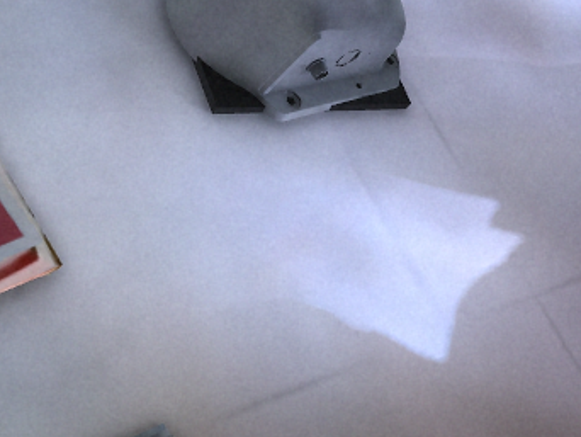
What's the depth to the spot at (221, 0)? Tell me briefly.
33.0 inches.
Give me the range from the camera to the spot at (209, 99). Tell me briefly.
The spot at (209, 99) sits about 33.7 inches away.
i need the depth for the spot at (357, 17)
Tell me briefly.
It's 33.6 inches away.
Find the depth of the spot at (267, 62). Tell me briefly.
Around 33.5 inches.
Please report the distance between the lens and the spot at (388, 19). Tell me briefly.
I'd say 35.1 inches.
